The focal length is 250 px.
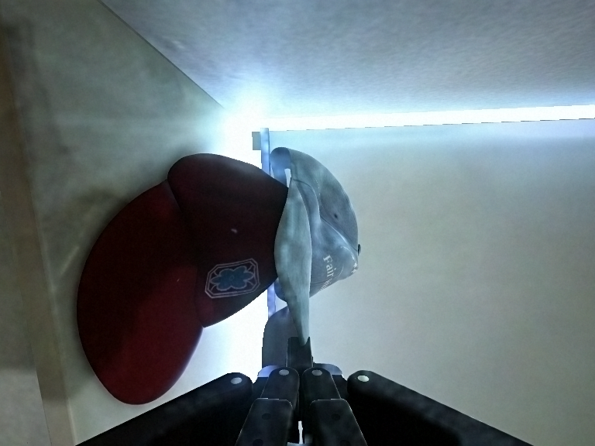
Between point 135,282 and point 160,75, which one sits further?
point 160,75

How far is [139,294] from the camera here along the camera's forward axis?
7.38 inches

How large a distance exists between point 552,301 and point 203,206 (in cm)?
67.7

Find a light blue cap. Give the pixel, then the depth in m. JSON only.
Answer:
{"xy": [330, 255], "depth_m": 0.222}

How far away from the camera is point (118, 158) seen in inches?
6.96

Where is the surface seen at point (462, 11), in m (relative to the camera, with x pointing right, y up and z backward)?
(0.121, 0.156, -0.182)

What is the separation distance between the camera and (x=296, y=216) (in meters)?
0.166

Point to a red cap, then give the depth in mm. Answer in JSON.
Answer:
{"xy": [146, 263], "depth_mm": 194}

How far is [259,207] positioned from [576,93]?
0.490 meters

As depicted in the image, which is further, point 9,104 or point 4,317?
point 4,317

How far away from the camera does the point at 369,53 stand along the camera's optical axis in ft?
0.781

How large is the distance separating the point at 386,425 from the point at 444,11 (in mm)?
258

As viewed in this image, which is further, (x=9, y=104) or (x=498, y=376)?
(x=498, y=376)

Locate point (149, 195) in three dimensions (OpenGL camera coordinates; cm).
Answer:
(-11.6, 2.1, -19.3)

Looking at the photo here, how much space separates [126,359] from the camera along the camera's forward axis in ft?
0.580

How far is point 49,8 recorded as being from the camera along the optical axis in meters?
0.132

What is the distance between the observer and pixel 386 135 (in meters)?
0.469

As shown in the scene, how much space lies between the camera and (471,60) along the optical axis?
255mm

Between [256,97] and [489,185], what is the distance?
0.451 metres
